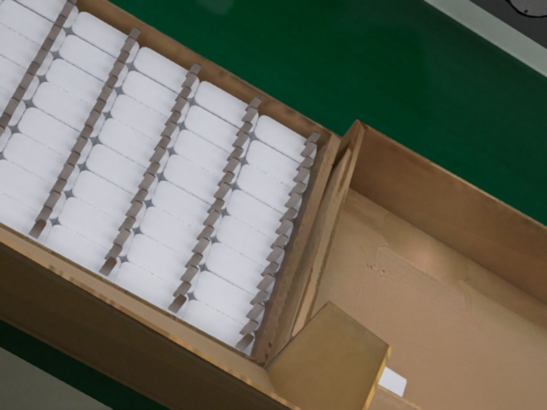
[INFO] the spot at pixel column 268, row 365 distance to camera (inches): 38
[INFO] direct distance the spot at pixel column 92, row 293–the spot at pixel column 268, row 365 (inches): 13
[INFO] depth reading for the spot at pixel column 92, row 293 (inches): 25
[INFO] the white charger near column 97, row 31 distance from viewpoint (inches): 43
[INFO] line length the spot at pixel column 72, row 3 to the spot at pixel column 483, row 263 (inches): 15
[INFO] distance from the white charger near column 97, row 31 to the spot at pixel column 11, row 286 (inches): 19
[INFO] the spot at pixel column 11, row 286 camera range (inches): 26
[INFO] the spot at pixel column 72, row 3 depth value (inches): 43
